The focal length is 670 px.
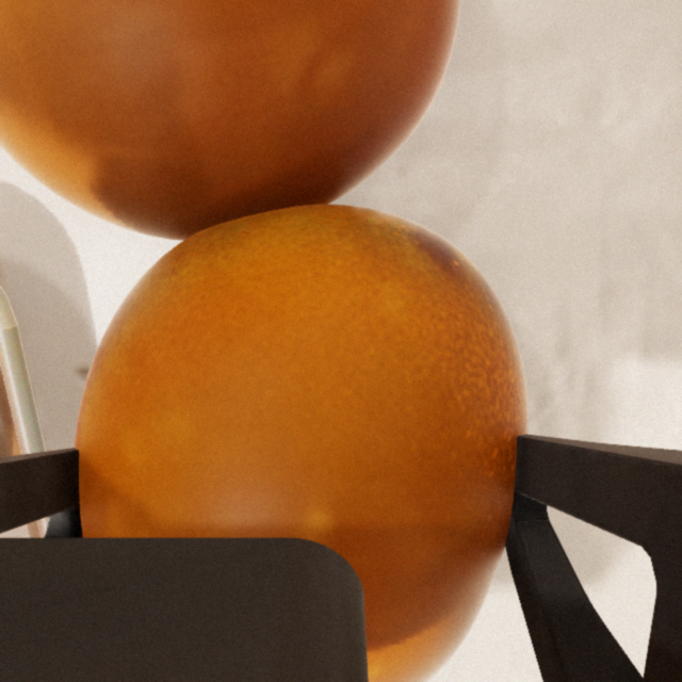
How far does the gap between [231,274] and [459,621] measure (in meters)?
0.073

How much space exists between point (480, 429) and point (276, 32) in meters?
0.068

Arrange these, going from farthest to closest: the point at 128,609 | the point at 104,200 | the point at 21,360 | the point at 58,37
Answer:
the point at 21,360
the point at 104,200
the point at 58,37
the point at 128,609

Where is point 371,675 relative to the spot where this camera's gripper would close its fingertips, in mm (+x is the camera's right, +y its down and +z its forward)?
(13, 30, -20)

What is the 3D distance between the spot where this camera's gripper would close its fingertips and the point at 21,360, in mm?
71

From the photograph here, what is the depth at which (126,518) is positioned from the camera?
107 mm

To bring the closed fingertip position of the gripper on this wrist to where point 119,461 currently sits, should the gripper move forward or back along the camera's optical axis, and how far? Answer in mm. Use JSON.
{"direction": "back", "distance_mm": 26}

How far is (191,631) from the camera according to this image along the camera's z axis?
4.3cm

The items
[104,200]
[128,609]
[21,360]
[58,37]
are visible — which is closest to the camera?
[128,609]

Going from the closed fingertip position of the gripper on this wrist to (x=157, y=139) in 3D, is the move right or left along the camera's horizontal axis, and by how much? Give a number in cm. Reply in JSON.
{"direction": "left", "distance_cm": 2.1}

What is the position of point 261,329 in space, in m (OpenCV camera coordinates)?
(-0.012, -0.002, 0.102)

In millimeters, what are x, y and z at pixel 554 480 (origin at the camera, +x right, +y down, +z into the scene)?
(31, 20, 98)

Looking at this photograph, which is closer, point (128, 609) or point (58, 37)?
point (128, 609)

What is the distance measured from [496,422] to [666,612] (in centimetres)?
4.5

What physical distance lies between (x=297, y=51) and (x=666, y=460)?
0.074 m

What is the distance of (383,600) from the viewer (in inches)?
4.13

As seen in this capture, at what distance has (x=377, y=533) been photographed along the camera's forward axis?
0.331 feet

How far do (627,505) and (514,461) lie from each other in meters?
0.040

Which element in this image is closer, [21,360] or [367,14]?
[367,14]

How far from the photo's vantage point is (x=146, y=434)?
0.104 m

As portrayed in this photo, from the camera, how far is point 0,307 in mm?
147

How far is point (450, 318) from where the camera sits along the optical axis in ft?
0.354

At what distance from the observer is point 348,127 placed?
0.111 meters

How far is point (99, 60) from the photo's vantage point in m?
0.097

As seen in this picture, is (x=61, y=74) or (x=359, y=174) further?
(x=359, y=174)

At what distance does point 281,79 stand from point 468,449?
6.4cm

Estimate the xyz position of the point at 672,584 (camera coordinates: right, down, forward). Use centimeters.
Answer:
(3.3, 2.4, 6.7)
